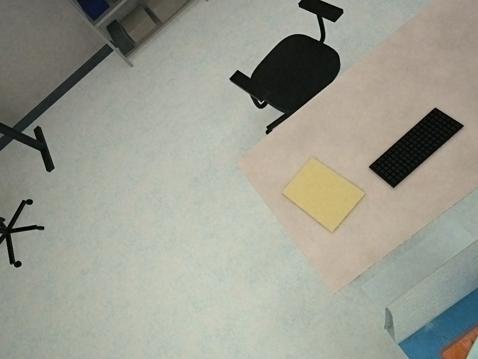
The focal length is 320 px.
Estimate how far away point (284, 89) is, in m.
1.921
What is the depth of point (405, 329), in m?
1.078
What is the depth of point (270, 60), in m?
2.037
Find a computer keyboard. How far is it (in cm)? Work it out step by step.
Pixel: (428, 127)
Endpoints: (380, 178), (449, 116)
Apparent span = √((449 - 380)² + (178 - 116)²) = 93 px
Real span ≈ 35.9 cm
Depth = focal length · real span / apparent span = 320 · 35.9 / 93 = 123.5 cm
